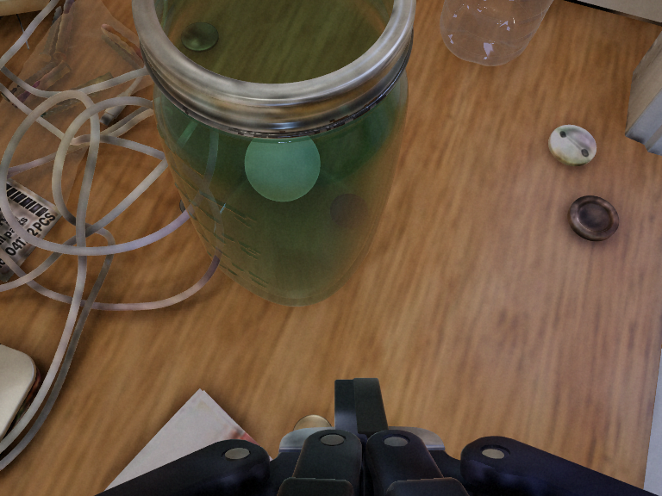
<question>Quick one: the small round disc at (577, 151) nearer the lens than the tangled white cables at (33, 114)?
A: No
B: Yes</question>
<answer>A</answer>
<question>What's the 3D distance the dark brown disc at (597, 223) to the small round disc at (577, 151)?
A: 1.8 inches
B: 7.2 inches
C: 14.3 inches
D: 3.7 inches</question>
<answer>A</answer>
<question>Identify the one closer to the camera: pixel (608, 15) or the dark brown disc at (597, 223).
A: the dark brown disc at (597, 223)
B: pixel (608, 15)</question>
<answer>A</answer>
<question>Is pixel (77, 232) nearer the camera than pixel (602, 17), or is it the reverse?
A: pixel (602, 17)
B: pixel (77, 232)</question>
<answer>B</answer>
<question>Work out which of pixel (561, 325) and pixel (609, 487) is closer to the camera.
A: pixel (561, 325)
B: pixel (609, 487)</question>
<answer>B</answer>
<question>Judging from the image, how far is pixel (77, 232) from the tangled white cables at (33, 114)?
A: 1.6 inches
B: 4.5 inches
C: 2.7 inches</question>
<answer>C</answer>
